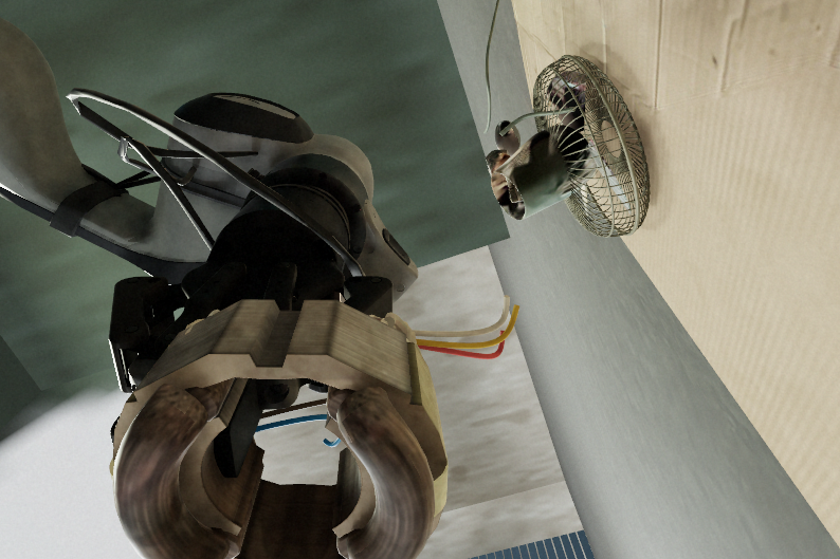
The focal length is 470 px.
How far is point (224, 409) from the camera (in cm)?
13.4
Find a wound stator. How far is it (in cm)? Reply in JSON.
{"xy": [391, 532], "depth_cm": 12.8}
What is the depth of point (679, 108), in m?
0.40
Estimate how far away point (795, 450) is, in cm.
40.6
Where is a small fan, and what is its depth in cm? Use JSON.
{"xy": [551, 180], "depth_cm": 53.2}
